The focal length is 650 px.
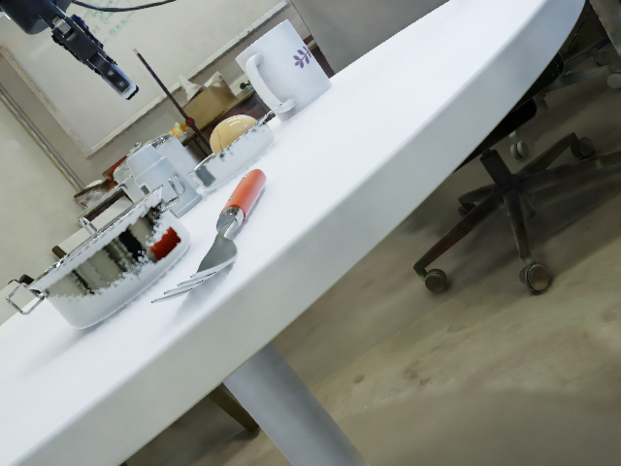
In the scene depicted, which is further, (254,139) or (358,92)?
(254,139)

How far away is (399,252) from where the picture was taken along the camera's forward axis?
7.968ft

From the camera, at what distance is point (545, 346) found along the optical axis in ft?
4.56

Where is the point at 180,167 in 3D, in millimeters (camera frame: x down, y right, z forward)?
(-78, -154, 776)

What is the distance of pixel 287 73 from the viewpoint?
783mm

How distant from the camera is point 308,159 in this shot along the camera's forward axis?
401 millimetres

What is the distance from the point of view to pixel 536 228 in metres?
1.89

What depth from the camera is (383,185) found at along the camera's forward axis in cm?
26.3

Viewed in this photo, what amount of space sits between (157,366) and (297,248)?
0.07 m

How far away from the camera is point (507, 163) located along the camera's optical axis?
98.49 inches

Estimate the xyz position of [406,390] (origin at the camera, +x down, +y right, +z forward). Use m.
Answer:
(0.384, 0.233, 1.592)

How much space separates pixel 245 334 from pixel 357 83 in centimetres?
43.8

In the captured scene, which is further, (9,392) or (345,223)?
(9,392)

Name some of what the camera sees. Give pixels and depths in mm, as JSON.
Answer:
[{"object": "office chair", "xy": [531, 175], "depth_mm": 1858}, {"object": "low steel pot", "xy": [122, 254], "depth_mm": 361}, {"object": "fork", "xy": [251, 191], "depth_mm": 375}, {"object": "white mug", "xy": [274, 75], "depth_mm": 785}, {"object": "small steel pan", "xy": [255, 139], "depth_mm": 621}]

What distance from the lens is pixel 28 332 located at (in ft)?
1.99

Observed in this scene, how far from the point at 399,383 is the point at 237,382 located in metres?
1.03

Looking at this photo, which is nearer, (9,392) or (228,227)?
(228,227)

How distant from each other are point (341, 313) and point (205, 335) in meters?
2.07
